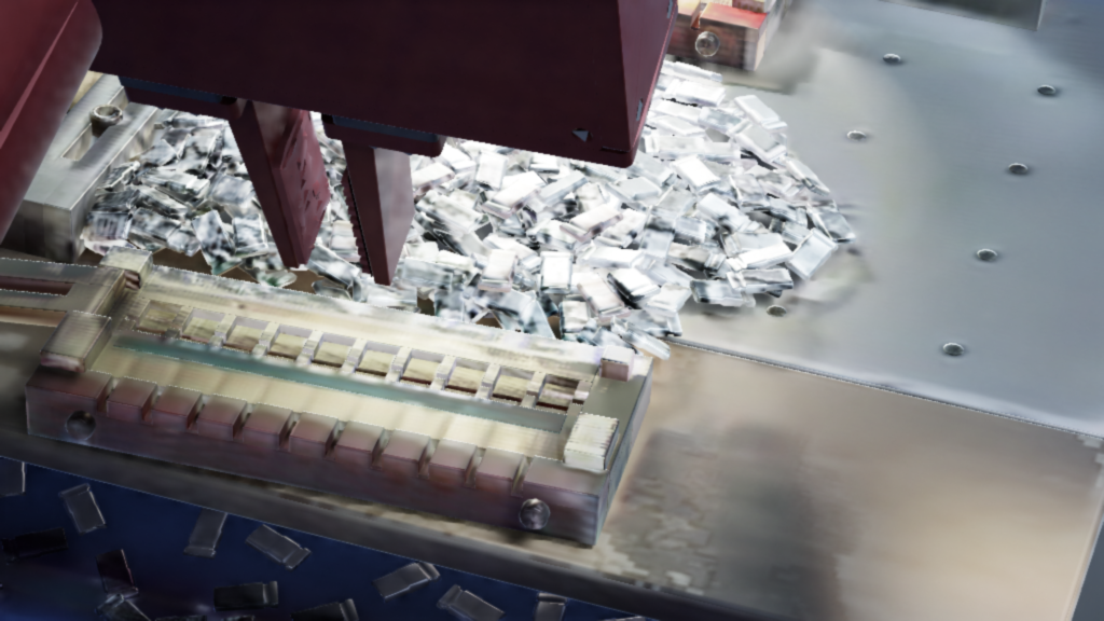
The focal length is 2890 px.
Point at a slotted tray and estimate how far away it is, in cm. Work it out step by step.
Pixel: (394, 410)
Edge pixels: (51, 335), (631, 449)
Size in the image = √((631 - 51)² + (449 - 335)²) = 591 px
Real size ≈ 14.9 cm
Depth = focal length × real size / size in the image = 2890 × 14.9 / 591 = 72.9 cm
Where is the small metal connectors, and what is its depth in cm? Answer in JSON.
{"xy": [110, 575], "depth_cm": 77.2}
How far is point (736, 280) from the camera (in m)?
0.781
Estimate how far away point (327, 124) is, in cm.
62.4
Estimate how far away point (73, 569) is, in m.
0.777
